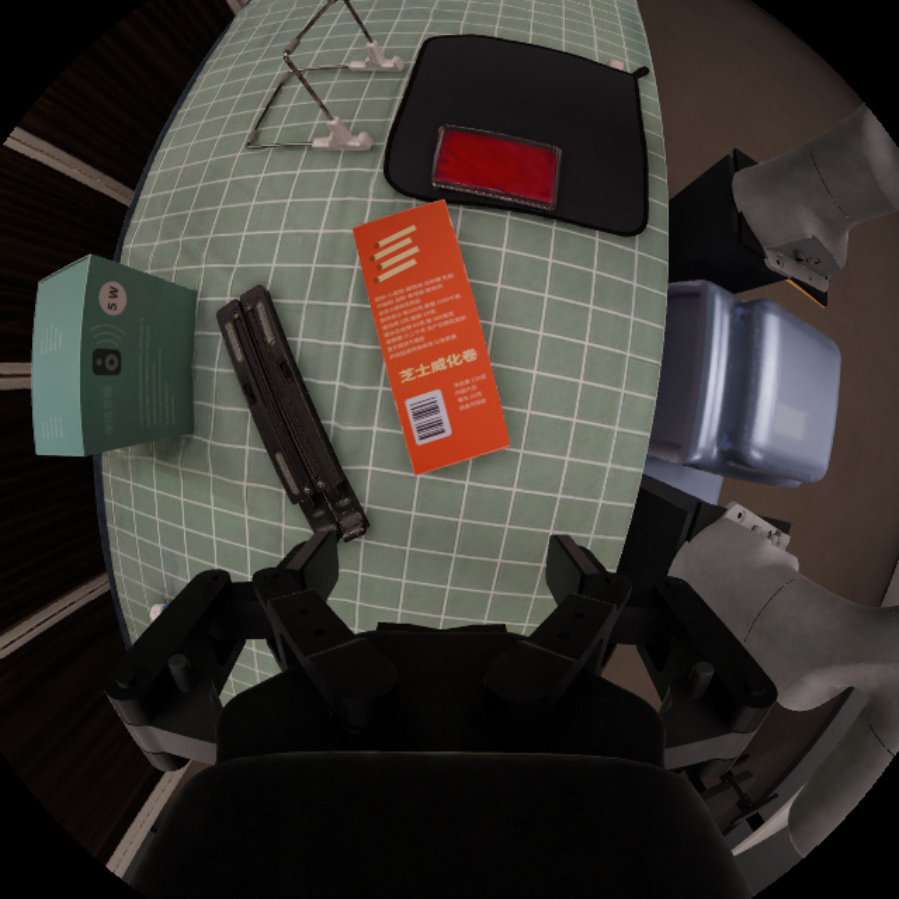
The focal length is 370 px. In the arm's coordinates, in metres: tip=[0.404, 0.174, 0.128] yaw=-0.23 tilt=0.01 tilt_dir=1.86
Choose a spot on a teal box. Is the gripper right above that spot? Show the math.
Teal box: at (129, 343)
Where the gripper would land: (445, 460)
Gap right in the image ~ -0.280 m
Gap up in the image ~ 0.114 m
Image right, in the arm's axes = (cos(yaw), sin(yaw)) = (cos(-0.23), sin(-0.23)) = (0.974, -0.228)
Image up, in the arm's axes = (-sin(yaw), cos(yaw)) = (0.228, 0.974)
Move = gap right * image right + gap up * image up = -0.280 * (0.974, -0.228) + 0.114 * (0.228, 0.974) = (-0.247, 0.175) m
New position = tip + move = (0.404, 0.174) + (-0.247, 0.175) = (0.157, 0.349) m
Distance to move = sqrt((-0.247)**2 + 0.175**2) = 0.303 m
Lined up (within 0.02 m)? 0.303 >= 0.02, so no
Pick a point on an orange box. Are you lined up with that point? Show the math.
Orange box: at (430, 329)
Where the gripper would land: (445, 460)
Gap right in the image ~ -0.014 m
Gap up in the image ~ 0.115 m
Image right, in the arm's axes = (cos(yaw), sin(yaw)) = (cos(-0.23), sin(-0.23)) = (0.974, -0.228)
Image up, in the arm's axes = (-sin(yaw), cos(yaw)) = (0.228, 0.974)
Move = gap right * image right + gap up * image up = -0.014 * (0.974, -0.228) + 0.115 * (0.228, 0.974) = (0.013, 0.115) m
New position = tip + move = (0.404, 0.174) + (0.013, 0.115) = (0.417, 0.289) m
Distance to move = sqrt(0.013**2 + 0.115**2) = 0.116 m
Lined up (within 0.02 m)? 0.116 >= 0.02, so no
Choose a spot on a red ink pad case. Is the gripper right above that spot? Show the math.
Red ink pad case: at (489, 153)
Where the gripper would land: (445, 460)
Gap right in the image ~ 0.037 m
Gap up in the image ~ 0.315 m
Image right, in the arm's axes = (cos(yaw), sin(yaw)) = (cos(-0.23), sin(-0.23)) = (0.974, -0.228)
Image up, in the arm's axes = (-sin(yaw), cos(yaw)) = (0.228, 0.974)
Move = gap right * image right + gap up * image up = 0.037 * (0.974, -0.228) + 0.315 * (0.228, 0.974) = (0.108, 0.298) m
New position = tip + move = (0.404, 0.174) + (0.108, 0.298) = (0.512, 0.472) m
Distance to move = sqrt(0.108**2 + 0.298**2) = 0.317 m
Lined up (within 0.02 m)? 0.317 >= 0.02, so no
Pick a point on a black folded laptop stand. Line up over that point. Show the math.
Black folded laptop stand: at (284, 403)
Where the gripper would land: (445, 460)
Gap right in the image ~ -0.153 m
Gap up in the image ~ 0.053 m
Image right, in the arm's axes = (cos(yaw), sin(yaw)) = (cos(-0.23), sin(-0.23)) = (0.974, -0.228)
Image up, in the arm's axes = (-sin(yaw), cos(yaw)) = (0.228, 0.974)
Move = gap right * image right + gap up * image up = -0.153 * (0.974, -0.228) + 0.053 * (0.228, 0.974) = (-0.137, 0.087) m
New position = tip + move = (0.404, 0.174) + (-0.137, 0.087) = (0.267, 0.261) m
Distance to move = sqrt((-0.137)**2 + 0.087**2) = 0.162 m
Lined up before moving (within 0.02 m)? 0.162 >= 0.02, so no
